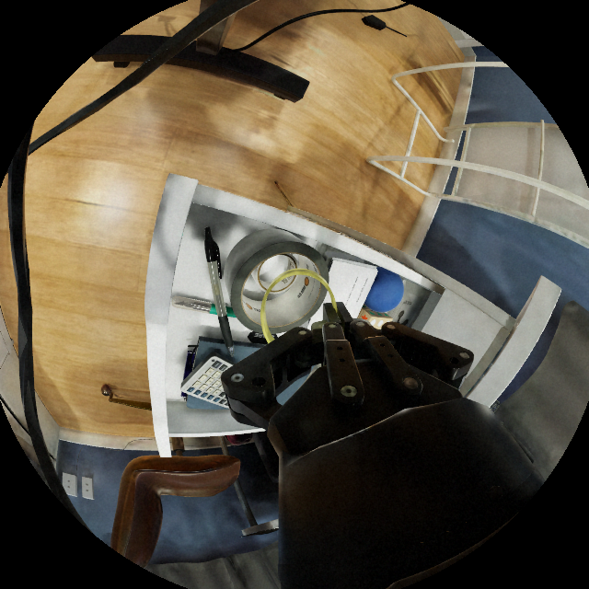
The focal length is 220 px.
<question>What's the camera's distance to the yellow wristband at pixel column 280, row 277 (cm)?</question>
<answer>Looks like 14.9 cm.</answer>
<question>Where along the depth axis is the pen at pixel column 226, row 335, counting from the camera (cm)?</question>
<answer>The depth is 21.9 cm.</answer>
<question>Where along the depth axis is the blue ball at pixel column 393, row 287, counting from the camera (cm)?</question>
<answer>25.8 cm from the camera.</answer>
<question>How far away does the spot at pixel column 107, row 277 sit from the point where this was shot (cm)?</question>
<answer>Depth: 53.7 cm.</answer>
<question>Depth comparison between the brown office chair at pixel column 176, row 471 and the spot at pixel column 247, row 254: which is farther?</question>
<answer>Farther: the brown office chair at pixel column 176, row 471</answer>
<question>What's the distance from my viewpoint to the spot at pixel column 236, row 87 (cm)?</question>
<answer>I'd say 42.6 cm.</answer>
<question>What distance is the spot at pixel column 415, row 292 from the camera at (cm)?</question>
<answer>Roughly 32.5 cm from the viewpoint.</answer>
